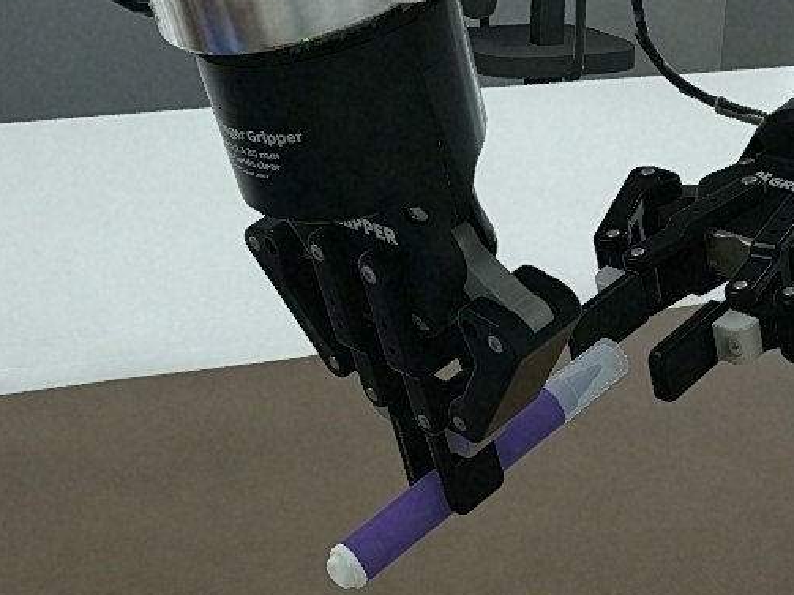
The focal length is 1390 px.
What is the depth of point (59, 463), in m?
0.81
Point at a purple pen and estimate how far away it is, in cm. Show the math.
Pixel: (378, 540)
Opposite edges: (332, 579), (443, 492)
Size in pixels = sqrt((443 - 332)^2 + (579 - 492)^2) = 141 px
Physical size ≈ 4.6 cm
Depth = focal length * physical size / size in pixels = 1390 * 4.6 / 141 = 45.3 cm
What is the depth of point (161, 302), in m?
1.06
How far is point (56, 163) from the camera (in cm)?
145.0
